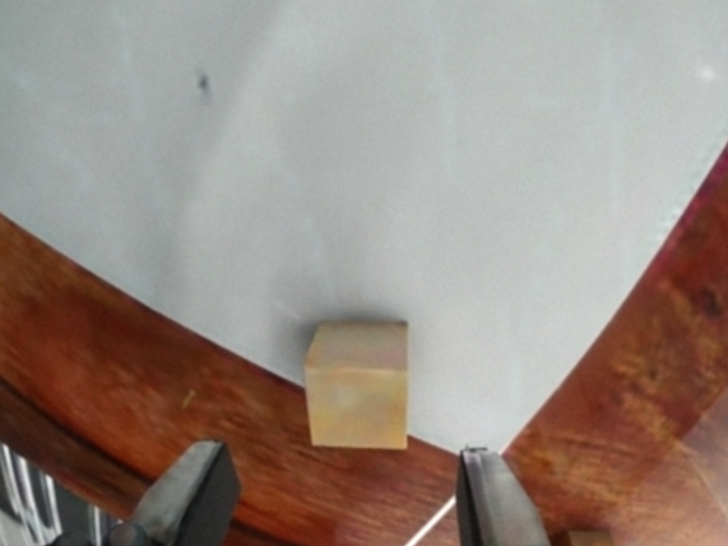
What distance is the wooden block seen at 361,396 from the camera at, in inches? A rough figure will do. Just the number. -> 5
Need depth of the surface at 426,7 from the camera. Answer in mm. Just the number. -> 109
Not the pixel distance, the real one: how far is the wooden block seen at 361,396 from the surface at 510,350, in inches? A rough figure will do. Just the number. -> 2
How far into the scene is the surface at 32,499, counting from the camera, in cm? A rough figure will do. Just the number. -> 23
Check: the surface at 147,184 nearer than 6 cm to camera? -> no
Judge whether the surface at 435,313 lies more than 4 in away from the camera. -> yes
